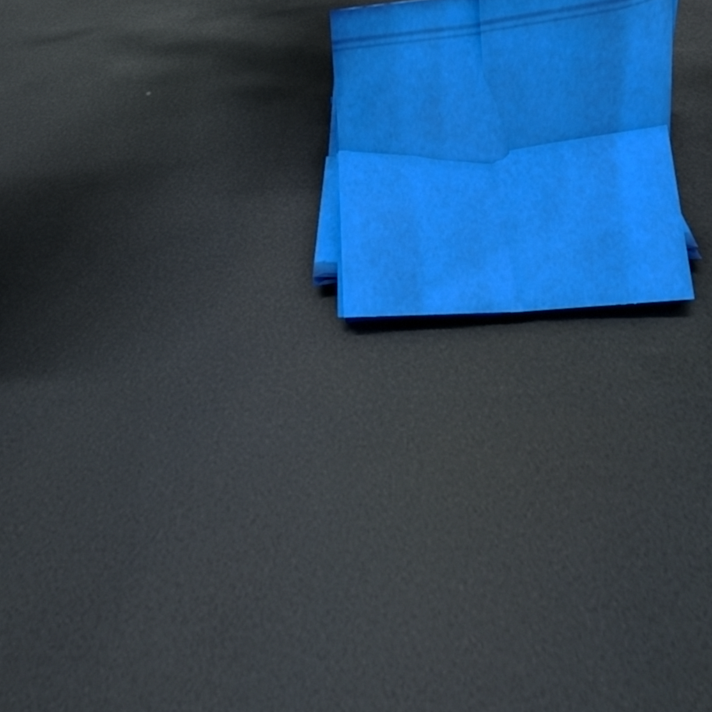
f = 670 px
If I'm looking through this camera, how far away is the point at <344, 253>? Use centimeters. -> 32.2 cm
Guess how far the point at <425, 534> is from the lens. Use centimeters. -> 28.2 cm
For this photo, is the point at <571, 642> or the point at <517, 185> closer to the camera? -> the point at <571, 642>
Estimate how far from the lens the folded garment near <522, 99> is. Use centimeters. -> 31.9 cm
From where this photo was taken, how far away is the point at <685, 40>? Use centimeters. -> 41.7 cm
i need the depth for the point at <292, 4>
Use centimeters. -> 47.2 cm
I want to know how far the point at <315, 406> is from the camera. Use centimeters. -> 31.3 cm
